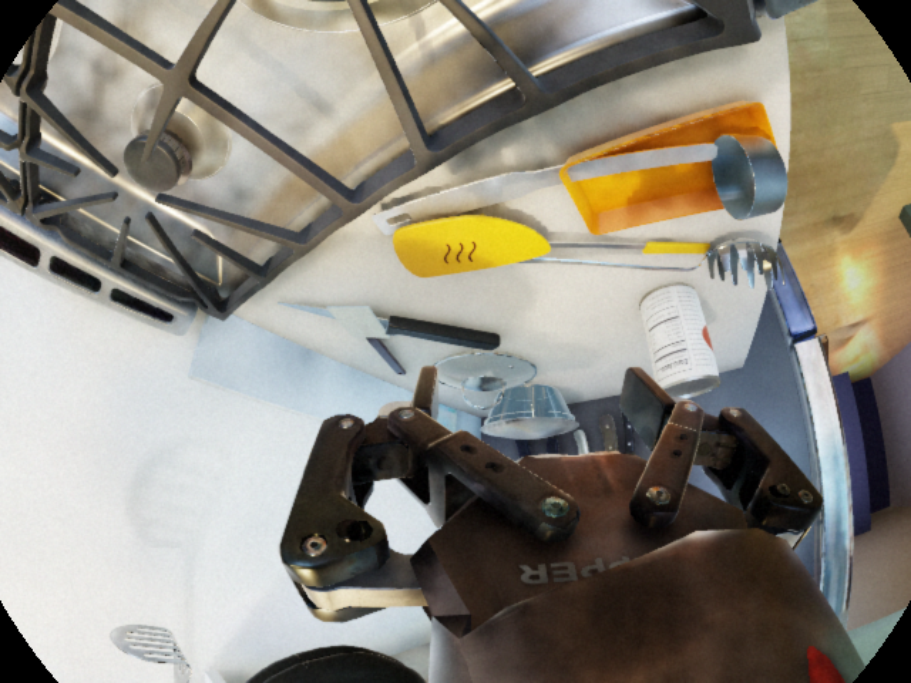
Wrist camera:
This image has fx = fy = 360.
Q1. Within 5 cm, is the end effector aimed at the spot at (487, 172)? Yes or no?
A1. No.

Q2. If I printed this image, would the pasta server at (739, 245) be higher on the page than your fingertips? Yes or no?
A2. Yes.

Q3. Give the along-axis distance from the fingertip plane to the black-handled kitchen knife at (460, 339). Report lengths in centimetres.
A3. Around 26.8 cm.

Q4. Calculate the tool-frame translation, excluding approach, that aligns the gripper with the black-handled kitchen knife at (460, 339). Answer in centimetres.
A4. Left: 3.4 cm, then down: 7.9 cm.

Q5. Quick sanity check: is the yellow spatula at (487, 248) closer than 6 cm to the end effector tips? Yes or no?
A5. No.

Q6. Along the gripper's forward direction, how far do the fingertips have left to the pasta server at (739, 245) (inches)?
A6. Around 4.4 in.

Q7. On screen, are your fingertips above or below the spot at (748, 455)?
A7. Above.

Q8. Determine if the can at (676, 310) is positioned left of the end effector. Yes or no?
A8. No.

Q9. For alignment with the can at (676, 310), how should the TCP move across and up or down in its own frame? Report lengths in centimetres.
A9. Right: 19.5 cm, then down: 1.1 cm.

